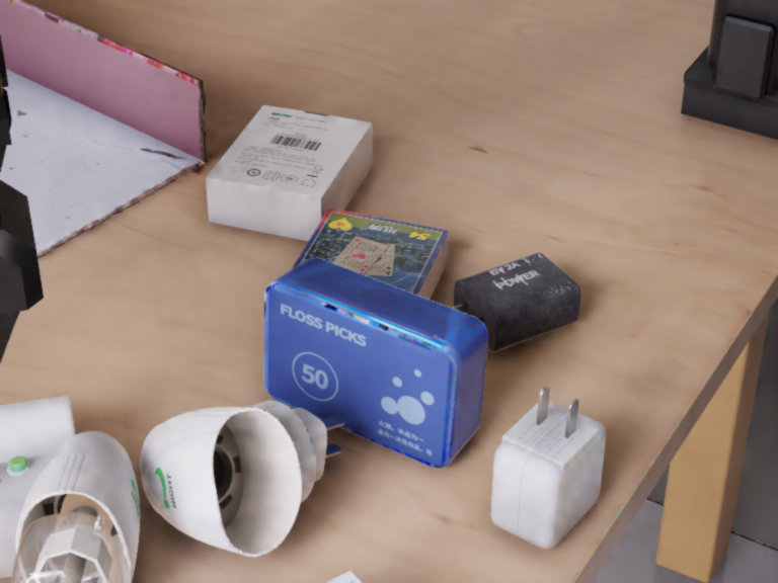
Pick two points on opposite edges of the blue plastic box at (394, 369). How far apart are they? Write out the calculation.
Physical size ~ 9.6 cm
Endpoints: (264, 320), (483, 403)
Size in the image = sqrt((483 - 264)**2 + (403 - 320)**2) = 234 px
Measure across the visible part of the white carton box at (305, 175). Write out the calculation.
Physical size ~ 7.1 cm
Endpoints: (220, 158), (359, 186)
Size in the image = sqrt((359 - 220)**2 + (186 - 158)**2) = 142 px
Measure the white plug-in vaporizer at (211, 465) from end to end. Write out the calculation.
Physical size ~ 6.6 cm
Endpoints: (141, 448), (310, 491)
Size in the image = sqrt((310 - 141)**2 + (491 - 448)**2) = 174 px
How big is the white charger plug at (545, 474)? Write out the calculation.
Physical size ~ 5.4 cm
Endpoints: (516, 535), (578, 410)
Size in the image = sqrt((578 - 516)**2 + (535 - 410)**2) = 140 px
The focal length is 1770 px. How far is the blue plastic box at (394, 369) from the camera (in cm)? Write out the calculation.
Distance = focal length * physical size / size in the image = 1770 * 9.6 / 234 = 72.6 cm
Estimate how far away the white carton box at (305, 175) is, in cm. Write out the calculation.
Distance = focal length * physical size / size in the image = 1770 * 7.1 / 142 = 88.5 cm
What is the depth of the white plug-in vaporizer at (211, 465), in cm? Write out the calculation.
Distance = focal length * physical size / size in the image = 1770 * 6.6 / 174 = 67.1 cm
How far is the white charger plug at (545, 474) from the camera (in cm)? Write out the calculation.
Distance = focal length * physical size / size in the image = 1770 * 5.4 / 140 = 68.3 cm
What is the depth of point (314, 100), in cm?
95.5
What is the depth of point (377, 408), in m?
0.712
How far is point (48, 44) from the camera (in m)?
0.940
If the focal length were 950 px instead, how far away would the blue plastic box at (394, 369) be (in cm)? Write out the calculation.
Distance = focal length * physical size / size in the image = 950 * 9.6 / 234 = 39.0 cm
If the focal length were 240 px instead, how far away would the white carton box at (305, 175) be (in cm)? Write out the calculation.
Distance = focal length * physical size / size in the image = 240 * 7.1 / 142 = 12.0 cm
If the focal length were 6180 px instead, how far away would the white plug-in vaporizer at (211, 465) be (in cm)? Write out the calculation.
Distance = focal length * physical size / size in the image = 6180 * 6.6 / 174 = 234.4 cm
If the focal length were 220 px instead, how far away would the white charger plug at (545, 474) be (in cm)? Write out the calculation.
Distance = focal length * physical size / size in the image = 220 * 5.4 / 140 = 8.5 cm
